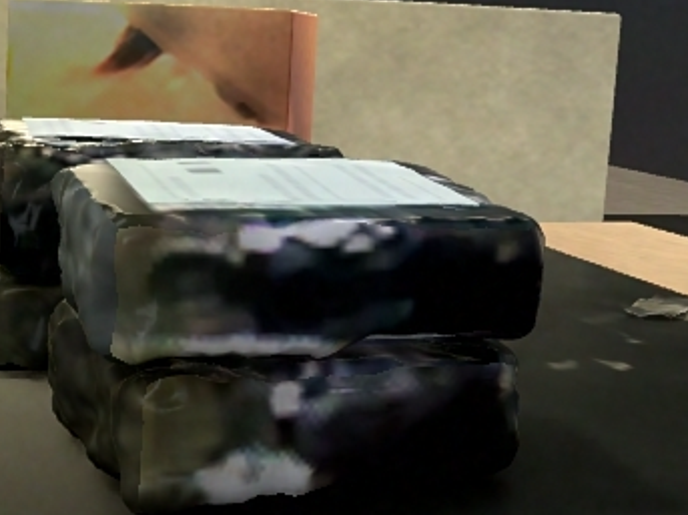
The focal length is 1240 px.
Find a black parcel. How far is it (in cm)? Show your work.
Position in the image: (303, 219)
Edge pixels: (58, 263), (545, 247)
Span in the image = √((545 − 58)² + (263 − 247)²) = 487 px
True span ≈ 19.3 cm
Depth = focal length × true span / span in the image = 1240 × 19.3 / 487 = 49.1 cm
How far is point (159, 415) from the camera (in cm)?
45.5
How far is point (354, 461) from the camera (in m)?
0.494
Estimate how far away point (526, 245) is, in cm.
49.5
